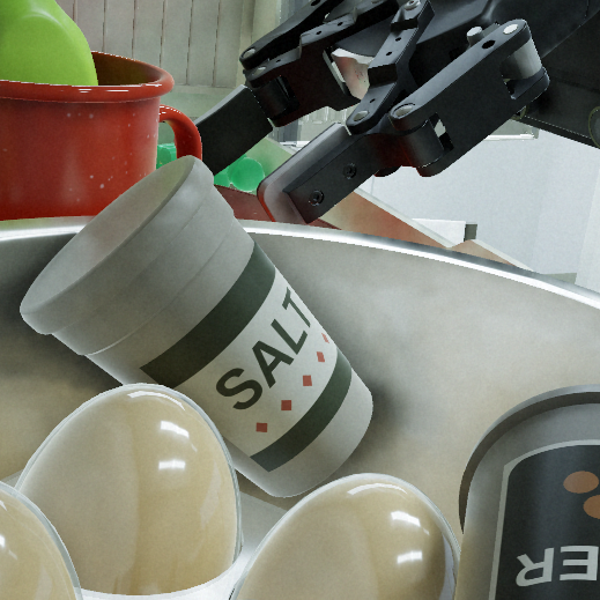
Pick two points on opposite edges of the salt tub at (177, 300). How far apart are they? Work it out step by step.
True span ≈ 6.6 cm
Edge pixels: (92, 219), (339, 466)
Span in pixels = √((339 − 92)² + (466 − 219)²) = 349 px
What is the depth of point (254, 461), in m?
0.175
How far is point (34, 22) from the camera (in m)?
0.293
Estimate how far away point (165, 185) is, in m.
0.165
